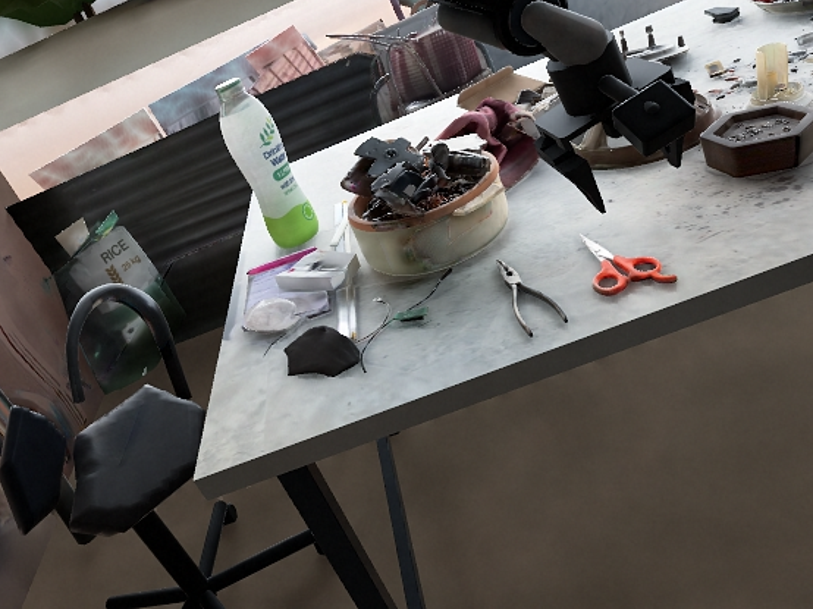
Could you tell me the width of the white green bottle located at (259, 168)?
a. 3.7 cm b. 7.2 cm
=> b
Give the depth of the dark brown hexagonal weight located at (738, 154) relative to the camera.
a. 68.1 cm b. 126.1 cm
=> a
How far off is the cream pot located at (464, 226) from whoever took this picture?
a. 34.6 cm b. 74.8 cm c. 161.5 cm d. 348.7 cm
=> b
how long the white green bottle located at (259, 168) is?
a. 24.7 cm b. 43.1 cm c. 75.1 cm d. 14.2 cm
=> a
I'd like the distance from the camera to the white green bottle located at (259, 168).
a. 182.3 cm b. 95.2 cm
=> b
